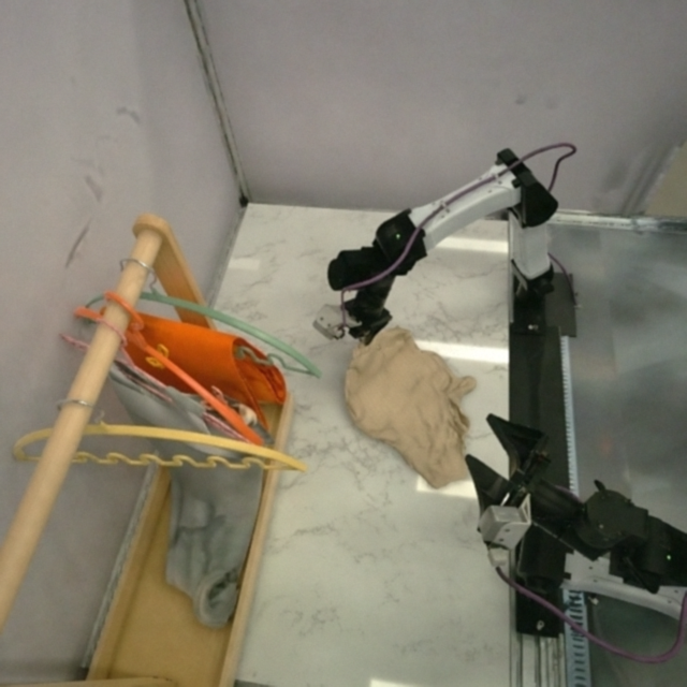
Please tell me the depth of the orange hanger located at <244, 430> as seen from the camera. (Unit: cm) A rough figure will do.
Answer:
The depth is 75 cm.
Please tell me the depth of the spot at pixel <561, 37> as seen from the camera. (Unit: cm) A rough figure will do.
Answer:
The depth is 107 cm.
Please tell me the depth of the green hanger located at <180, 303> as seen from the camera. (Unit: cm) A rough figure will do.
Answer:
The depth is 72 cm.
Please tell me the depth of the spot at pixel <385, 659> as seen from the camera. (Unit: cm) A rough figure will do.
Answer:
The depth is 93 cm.
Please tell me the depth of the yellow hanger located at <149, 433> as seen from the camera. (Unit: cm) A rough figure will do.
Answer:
The depth is 63 cm.
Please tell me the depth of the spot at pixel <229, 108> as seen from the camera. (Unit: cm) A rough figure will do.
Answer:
The depth is 133 cm.
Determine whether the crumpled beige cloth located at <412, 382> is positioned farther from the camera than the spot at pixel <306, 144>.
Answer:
nope
